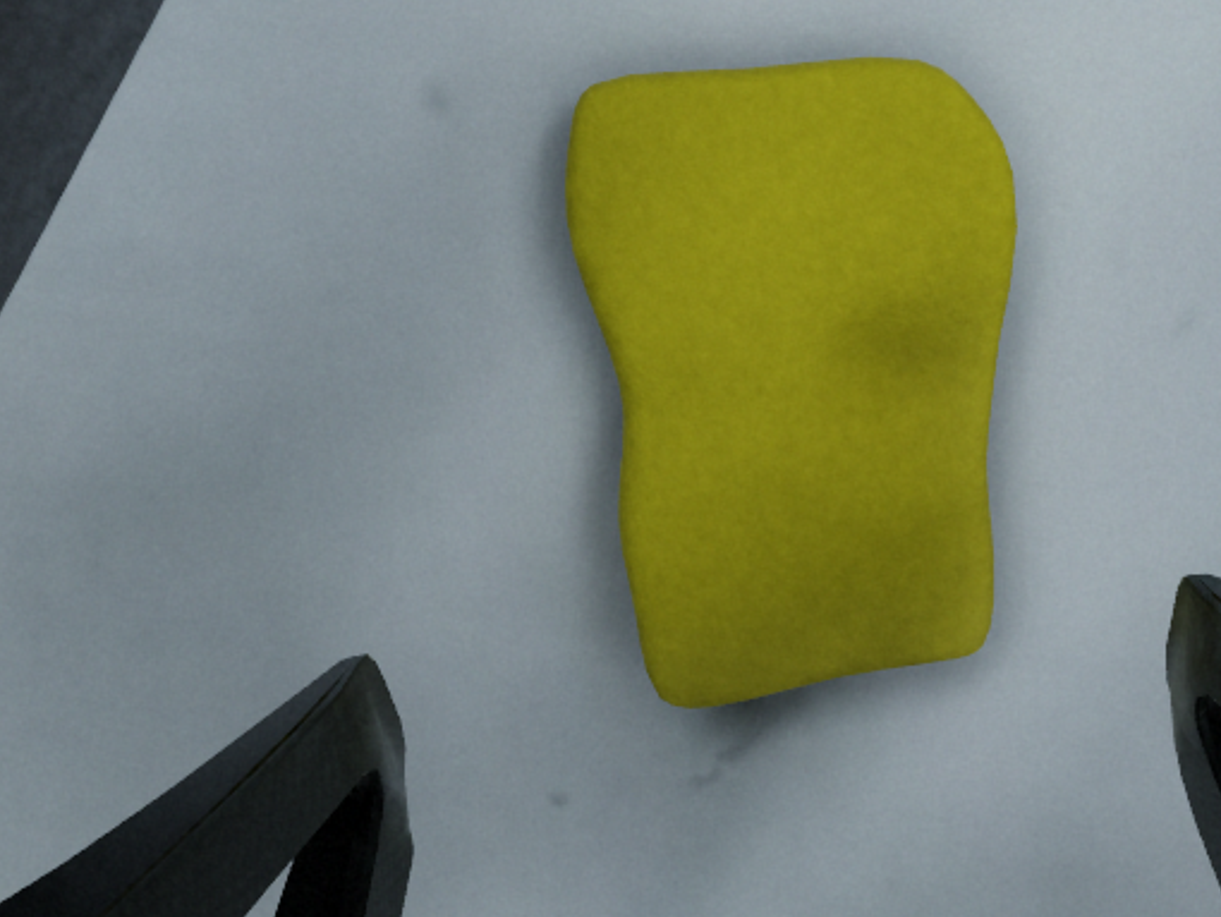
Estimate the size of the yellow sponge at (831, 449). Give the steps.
Real span ≈ 9.0 cm
Opposite edges: (767, 67), (869, 672)
Apparent span = √((869 - 767)² + (672 - 67)²) = 614 px
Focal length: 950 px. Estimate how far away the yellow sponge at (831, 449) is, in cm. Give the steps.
Depth = focal length × real span / apparent span = 950 × 9.0 / 614 = 13.9 cm
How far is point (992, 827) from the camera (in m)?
0.181
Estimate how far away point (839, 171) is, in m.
0.128
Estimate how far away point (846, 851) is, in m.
0.183
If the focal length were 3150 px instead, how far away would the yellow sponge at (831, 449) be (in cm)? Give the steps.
Depth = focal length × real span / apparent span = 3150 × 9.0 / 614 = 46.2 cm
